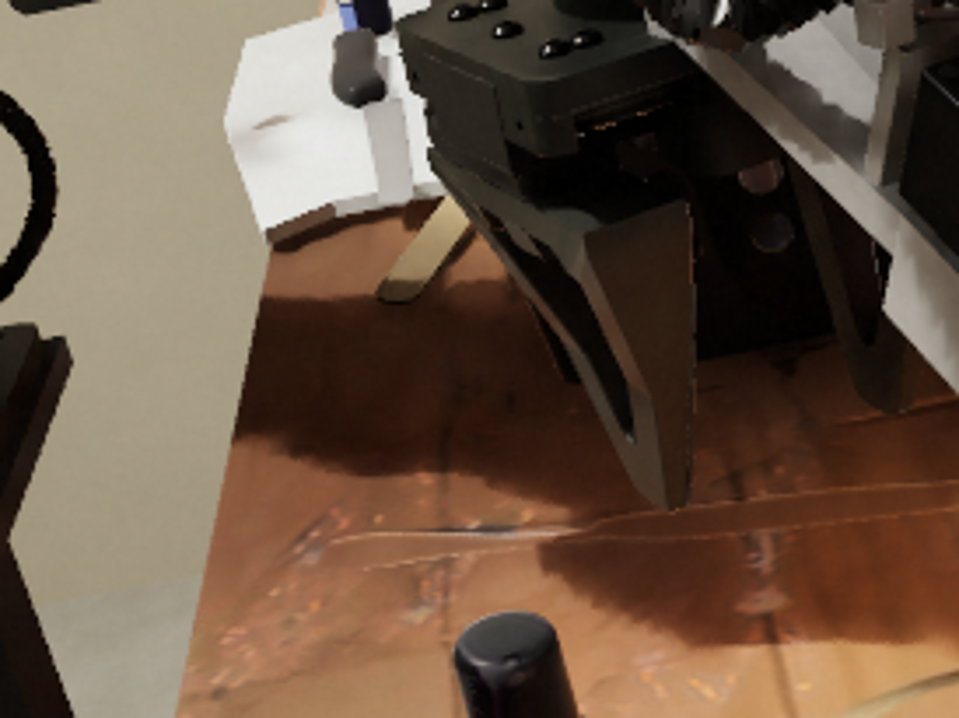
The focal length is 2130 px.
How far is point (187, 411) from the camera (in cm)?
225.3
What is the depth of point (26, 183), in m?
2.126
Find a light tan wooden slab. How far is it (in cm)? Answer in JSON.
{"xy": [407, 267], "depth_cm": 81.8}
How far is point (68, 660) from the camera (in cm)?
223.9
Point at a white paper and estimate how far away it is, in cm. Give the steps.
Position in the image: (309, 152)
Edge pixels: (231, 150), (363, 109)
Apparent span = √((363 - 231)² + (150 - 109)²) = 138 px
Actual span ≈ 6.4 cm
Depth = focal length × actual span / apparent span = 2130 × 6.4 / 138 = 98.8 cm
